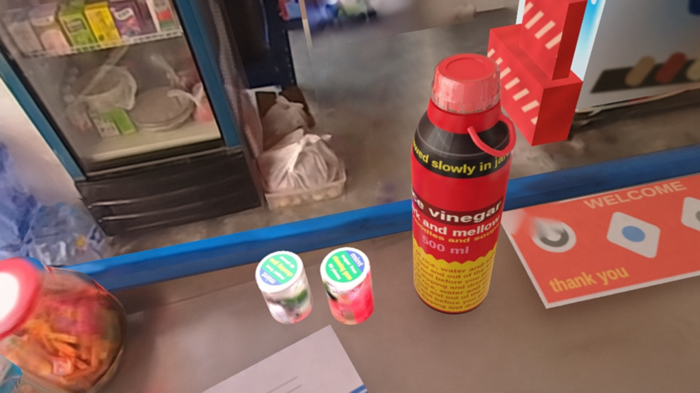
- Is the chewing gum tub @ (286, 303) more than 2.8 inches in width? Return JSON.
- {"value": false}
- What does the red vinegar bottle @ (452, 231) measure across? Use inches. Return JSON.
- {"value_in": 3.2}
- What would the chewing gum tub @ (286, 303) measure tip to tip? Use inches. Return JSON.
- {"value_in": 3.3}
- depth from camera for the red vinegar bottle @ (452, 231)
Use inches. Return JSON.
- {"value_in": 15.6}
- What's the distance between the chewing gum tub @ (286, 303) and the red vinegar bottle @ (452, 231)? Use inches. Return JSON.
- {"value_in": 7.7}
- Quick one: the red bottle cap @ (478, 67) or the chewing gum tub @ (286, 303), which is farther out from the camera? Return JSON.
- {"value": "chewing gum tub"}
